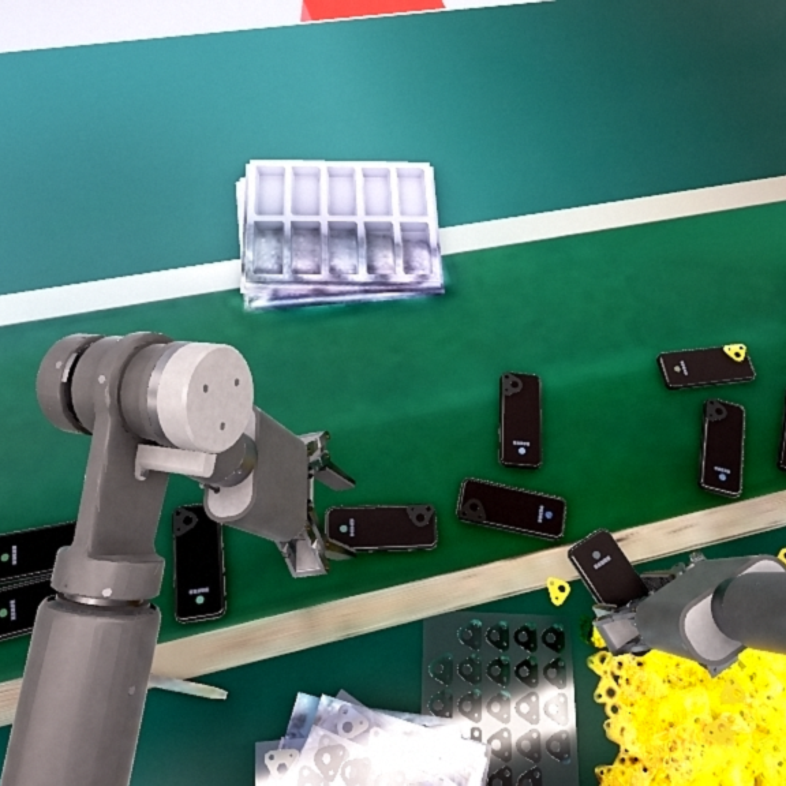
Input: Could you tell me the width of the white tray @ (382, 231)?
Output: The estimated width of the white tray @ (382, 231) is 9.1 in.
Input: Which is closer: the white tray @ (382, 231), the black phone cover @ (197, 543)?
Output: Comparing the white tray @ (382, 231) and the black phone cover @ (197, 543), the smaller distance from the camera belongs to the black phone cover.
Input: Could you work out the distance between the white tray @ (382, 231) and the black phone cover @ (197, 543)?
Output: The white tray @ (382, 231) and the black phone cover @ (197, 543) are 16.6 in apart.
